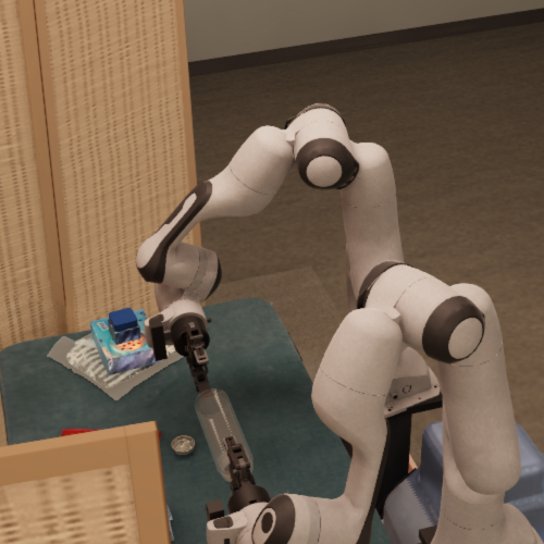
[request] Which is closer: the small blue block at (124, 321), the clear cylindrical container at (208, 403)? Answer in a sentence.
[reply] Comparing the small blue block at (124, 321) and the clear cylindrical container at (208, 403), the smaller distance from the camera belongs to the clear cylindrical container.
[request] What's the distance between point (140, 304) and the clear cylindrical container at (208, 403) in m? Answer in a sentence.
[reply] Point (140, 304) and the clear cylindrical container at (208, 403) are 1.11 metres apart.
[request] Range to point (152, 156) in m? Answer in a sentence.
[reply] Point (152, 156) sits 2.83 metres from the camera.
